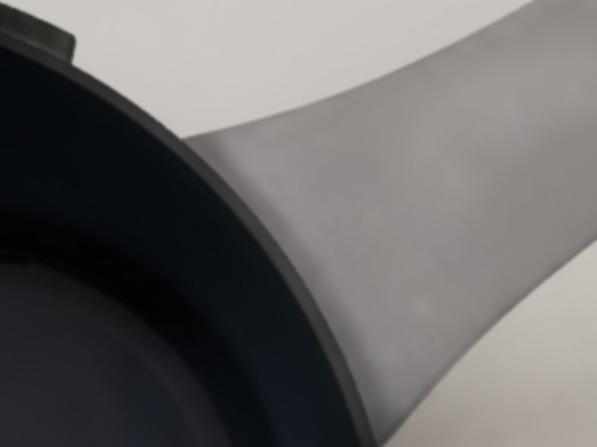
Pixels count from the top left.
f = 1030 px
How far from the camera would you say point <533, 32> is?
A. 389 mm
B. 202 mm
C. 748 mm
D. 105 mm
D
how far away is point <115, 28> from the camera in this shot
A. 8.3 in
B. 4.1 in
A
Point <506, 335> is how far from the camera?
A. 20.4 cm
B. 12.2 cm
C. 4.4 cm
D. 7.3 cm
A
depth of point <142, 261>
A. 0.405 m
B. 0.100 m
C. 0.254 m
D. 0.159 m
D
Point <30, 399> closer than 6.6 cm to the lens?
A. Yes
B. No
B
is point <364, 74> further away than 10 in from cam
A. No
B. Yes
A
